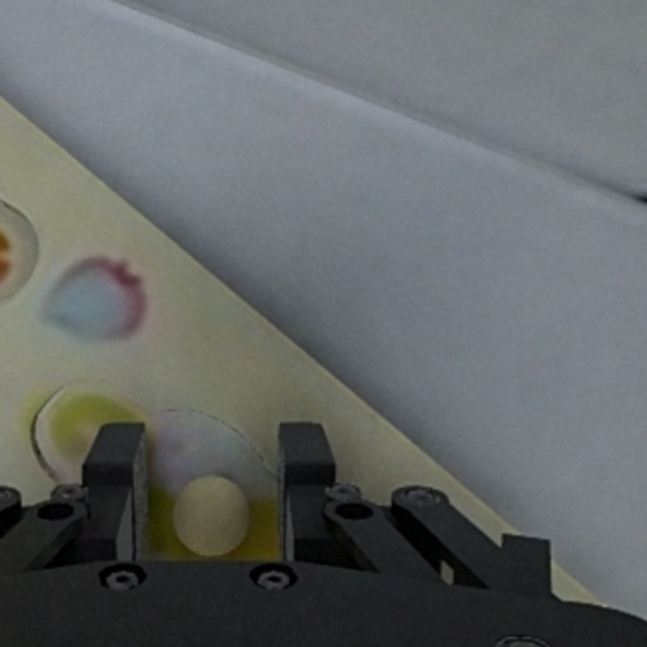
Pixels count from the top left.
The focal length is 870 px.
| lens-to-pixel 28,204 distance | 6.3 inches |
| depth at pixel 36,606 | 3.3 inches |
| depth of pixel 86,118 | 6.9 inches |
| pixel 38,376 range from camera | 6.0 inches |
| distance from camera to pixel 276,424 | 6.1 inches |
